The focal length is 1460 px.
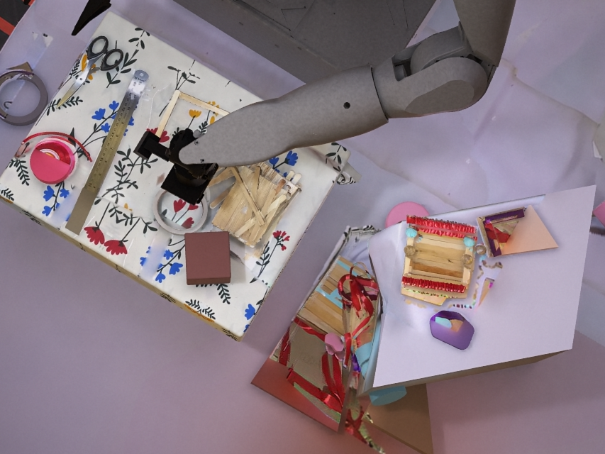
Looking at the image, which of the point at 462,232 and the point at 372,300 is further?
the point at 372,300

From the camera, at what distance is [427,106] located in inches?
89.06

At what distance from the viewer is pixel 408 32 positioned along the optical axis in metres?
2.70

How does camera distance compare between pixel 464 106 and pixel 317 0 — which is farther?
pixel 317 0

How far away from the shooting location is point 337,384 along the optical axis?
2792 mm

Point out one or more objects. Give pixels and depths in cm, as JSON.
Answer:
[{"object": "white tape roll", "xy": [157, 196], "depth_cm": 262.3}, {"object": "small brown box", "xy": [213, 268], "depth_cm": 255.5}, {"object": "red ribbon roll", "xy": [54, 161], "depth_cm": 260.5}, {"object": "decorated stick board", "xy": [450, 246], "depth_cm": 258.7}]

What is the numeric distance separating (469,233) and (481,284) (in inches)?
3.61

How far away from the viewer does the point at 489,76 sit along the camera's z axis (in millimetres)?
2270

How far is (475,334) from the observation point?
257.4 centimetres

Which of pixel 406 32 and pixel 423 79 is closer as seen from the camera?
pixel 423 79

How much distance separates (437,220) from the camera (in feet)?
8.48

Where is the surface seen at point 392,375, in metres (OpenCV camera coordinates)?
(0.157, 0.259, 2.550)

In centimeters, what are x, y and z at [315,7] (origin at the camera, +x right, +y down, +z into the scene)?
(2.5, -40.5, 269.8)

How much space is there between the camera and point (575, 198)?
2.63m

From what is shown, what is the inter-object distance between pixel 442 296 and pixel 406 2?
0.56 meters

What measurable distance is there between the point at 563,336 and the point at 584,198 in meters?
0.26

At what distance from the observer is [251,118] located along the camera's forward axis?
2.30 metres

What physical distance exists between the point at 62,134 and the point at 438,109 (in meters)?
0.75
